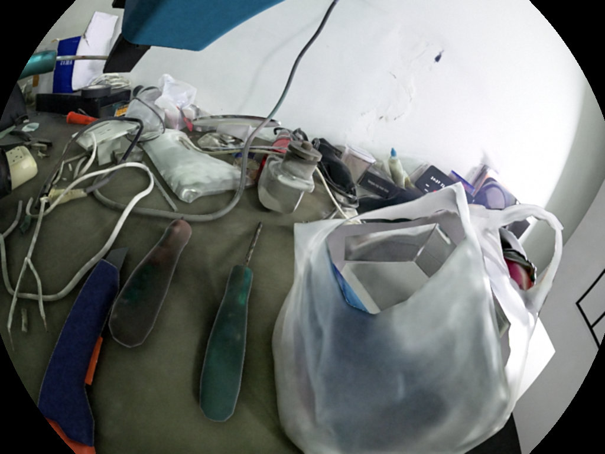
Measured point to point, the blue utility knife at pixel 96,311 and the dark green screwdriver at pixel 235,302 are 4.2in apart.
Comparing the glue bottle at pixel 393,166 and the white plastic bag at pixel 413,381, the more distant object is the glue bottle.
Between point 298,161 and the blue utility knife at pixel 96,311, the one more in the foreground is the blue utility knife at pixel 96,311.
The estimated depth of the dark green screwdriver at pixel 235,302 from the camera is 5.9in.
The estimated depth of point 299,362 from the camera is 3.8in.
